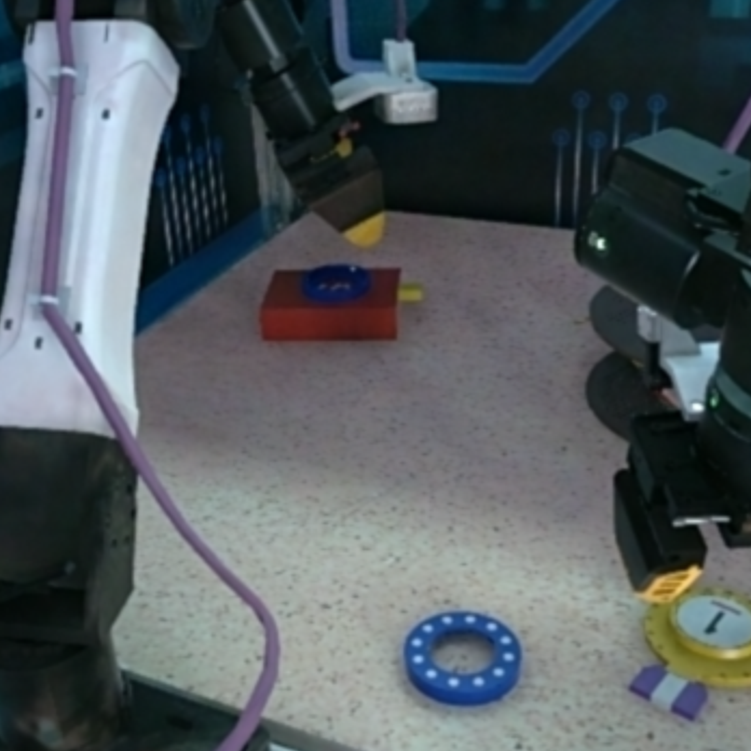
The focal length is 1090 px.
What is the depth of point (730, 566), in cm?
62.6
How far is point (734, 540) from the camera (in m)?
0.477
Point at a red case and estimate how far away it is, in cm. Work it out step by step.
Pixel: (288, 307)
Opposite edges: (261, 304), (401, 304)
Apparent span = 401 - 261 = 140 px
Physical span: about 11.9 cm
Distance = focal length * physical span / apparent span = 1090 * 11.9 / 140 = 92.7 cm
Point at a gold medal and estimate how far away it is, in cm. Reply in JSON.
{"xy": [661, 637], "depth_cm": 57.1}
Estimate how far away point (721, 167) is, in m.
0.448
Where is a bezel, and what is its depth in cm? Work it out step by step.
Pixel: (331, 275)
Opposite edges: (299, 282), (371, 282)
Apparent span = 371 - 299 = 72 px
Physical span: about 6.1 cm
Distance = focal length * physical span / apparent span = 1090 * 6.1 / 72 = 92.3 cm
